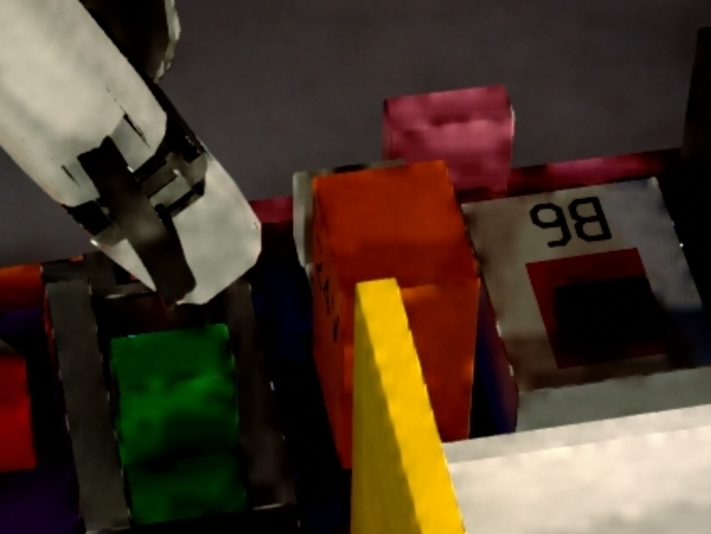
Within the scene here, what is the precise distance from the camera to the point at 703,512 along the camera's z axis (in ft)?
1.001

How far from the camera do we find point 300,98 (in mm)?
589

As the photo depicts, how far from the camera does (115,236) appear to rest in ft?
1.060

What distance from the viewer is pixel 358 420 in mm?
282

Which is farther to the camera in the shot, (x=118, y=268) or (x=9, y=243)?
(x=9, y=243)

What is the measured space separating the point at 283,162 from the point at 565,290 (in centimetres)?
11.4

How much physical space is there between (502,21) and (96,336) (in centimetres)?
15.0

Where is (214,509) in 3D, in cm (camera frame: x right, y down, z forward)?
(-2.3, 4.0, 46.9)

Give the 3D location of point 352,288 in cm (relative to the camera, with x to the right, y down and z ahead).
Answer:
(0.0, 0.3, 44.2)

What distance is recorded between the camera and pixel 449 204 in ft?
1.491

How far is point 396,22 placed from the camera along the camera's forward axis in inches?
23.79

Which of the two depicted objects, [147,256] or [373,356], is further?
[147,256]

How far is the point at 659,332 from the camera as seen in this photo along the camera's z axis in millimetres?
479

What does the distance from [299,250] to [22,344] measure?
5.2cm

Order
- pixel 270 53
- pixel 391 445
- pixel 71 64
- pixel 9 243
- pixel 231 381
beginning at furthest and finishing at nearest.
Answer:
pixel 270 53, pixel 9 243, pixel 231 381, pixel 71 64, pixel 391 445

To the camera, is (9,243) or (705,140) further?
(9,243)

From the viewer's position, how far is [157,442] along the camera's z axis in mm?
471

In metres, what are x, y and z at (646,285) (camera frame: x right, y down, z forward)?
(0.049, 0.003, 0.478)

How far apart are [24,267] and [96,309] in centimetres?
4.1

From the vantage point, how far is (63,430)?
1.666ft

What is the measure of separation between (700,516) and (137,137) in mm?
74

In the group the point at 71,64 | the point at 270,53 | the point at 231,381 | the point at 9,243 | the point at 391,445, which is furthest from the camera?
the point at 270,53

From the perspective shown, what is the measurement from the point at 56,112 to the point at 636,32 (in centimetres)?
32.3
